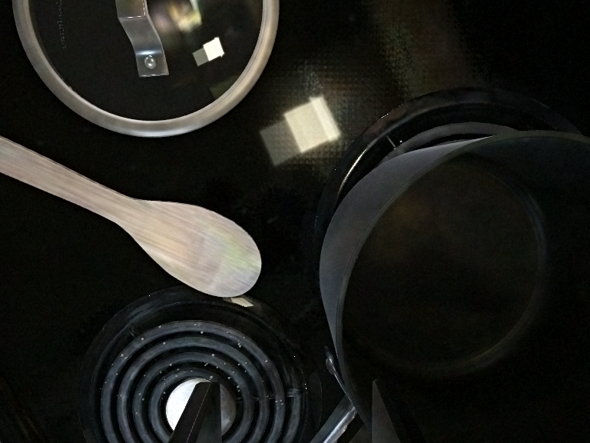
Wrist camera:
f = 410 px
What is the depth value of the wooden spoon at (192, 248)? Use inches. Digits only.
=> 11.7
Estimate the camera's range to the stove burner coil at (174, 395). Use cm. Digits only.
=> 30.4
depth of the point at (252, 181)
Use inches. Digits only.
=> 11.8
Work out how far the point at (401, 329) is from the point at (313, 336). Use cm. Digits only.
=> 6.7
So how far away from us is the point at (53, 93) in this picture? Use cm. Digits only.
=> 28.8
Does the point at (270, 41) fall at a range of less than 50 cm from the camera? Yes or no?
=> Yes
